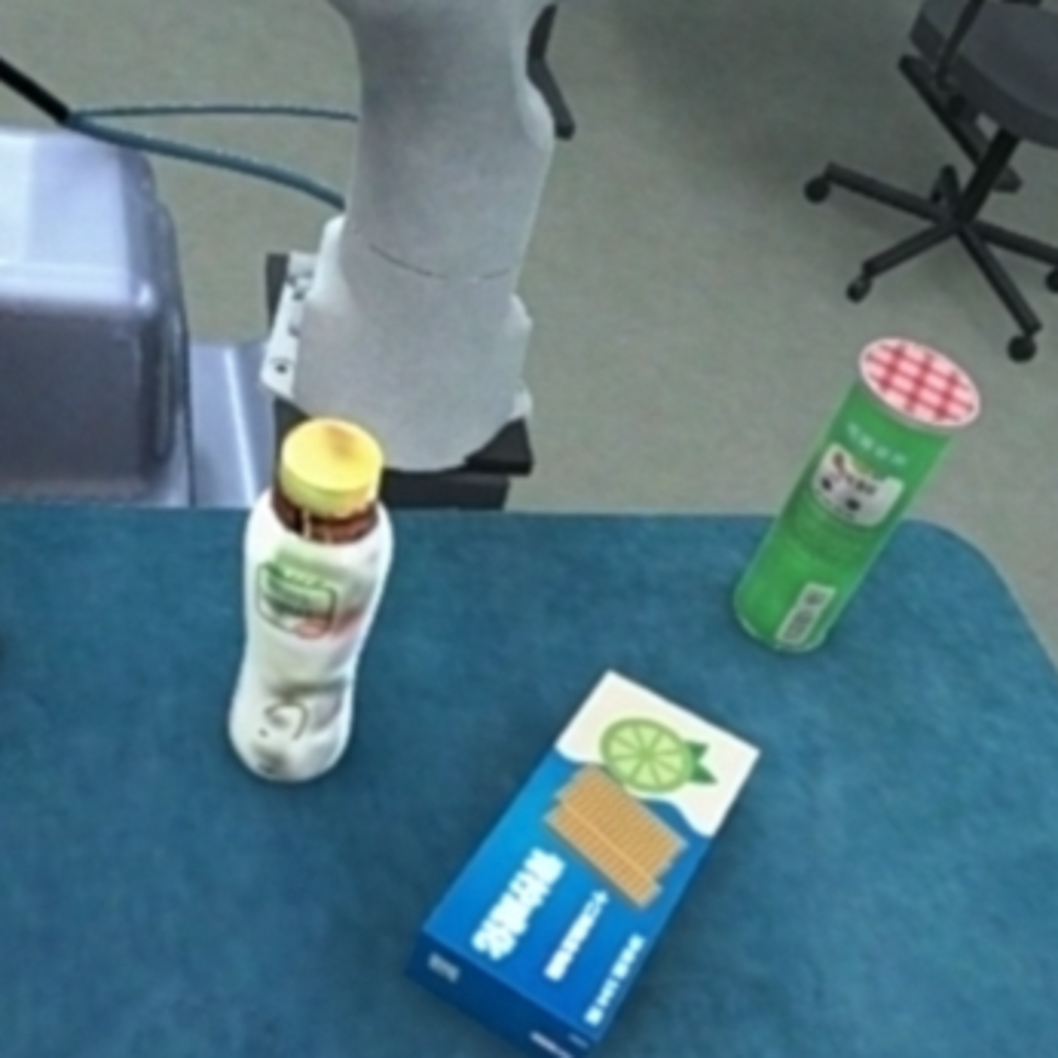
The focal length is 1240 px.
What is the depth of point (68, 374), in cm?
84.6
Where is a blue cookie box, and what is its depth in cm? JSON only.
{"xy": [524, 924], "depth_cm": 58.3}
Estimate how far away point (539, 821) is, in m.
0.622
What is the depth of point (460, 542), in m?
0.797
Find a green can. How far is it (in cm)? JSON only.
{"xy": [778, 600], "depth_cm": 78.9}
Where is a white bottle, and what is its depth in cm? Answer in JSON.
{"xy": [319, 551], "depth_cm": 52.6}
